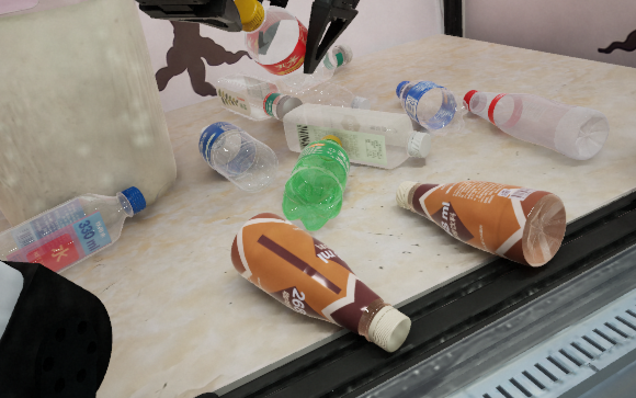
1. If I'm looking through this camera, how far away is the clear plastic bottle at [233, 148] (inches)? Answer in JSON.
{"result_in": 23.9}
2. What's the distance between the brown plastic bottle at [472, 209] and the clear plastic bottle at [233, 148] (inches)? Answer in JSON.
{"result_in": 11.6}
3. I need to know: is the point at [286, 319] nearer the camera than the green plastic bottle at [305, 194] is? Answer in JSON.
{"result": true}
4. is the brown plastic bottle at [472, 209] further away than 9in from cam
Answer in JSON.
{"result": true}
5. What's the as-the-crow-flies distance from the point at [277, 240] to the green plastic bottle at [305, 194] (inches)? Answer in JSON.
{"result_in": 4.0}
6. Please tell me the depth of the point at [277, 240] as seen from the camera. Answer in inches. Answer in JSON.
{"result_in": 16.4}
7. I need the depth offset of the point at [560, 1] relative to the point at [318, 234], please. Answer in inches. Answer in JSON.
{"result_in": 17.3}
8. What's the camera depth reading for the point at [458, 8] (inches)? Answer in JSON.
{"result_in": 47.0}
